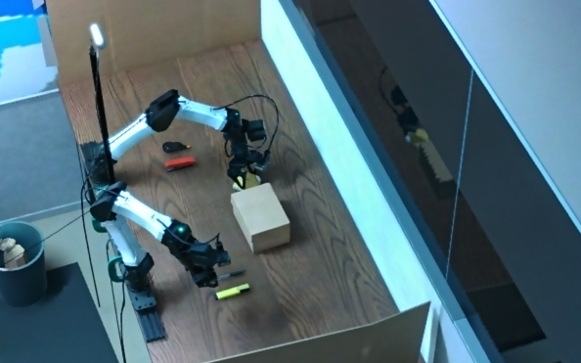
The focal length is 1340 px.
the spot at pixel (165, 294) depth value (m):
4.37
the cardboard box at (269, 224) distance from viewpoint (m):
4.44
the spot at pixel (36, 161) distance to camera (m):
5.33
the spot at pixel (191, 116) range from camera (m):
4.46
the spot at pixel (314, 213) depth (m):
4.60
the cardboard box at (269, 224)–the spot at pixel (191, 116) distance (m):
0.44
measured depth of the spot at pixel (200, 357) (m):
4.20
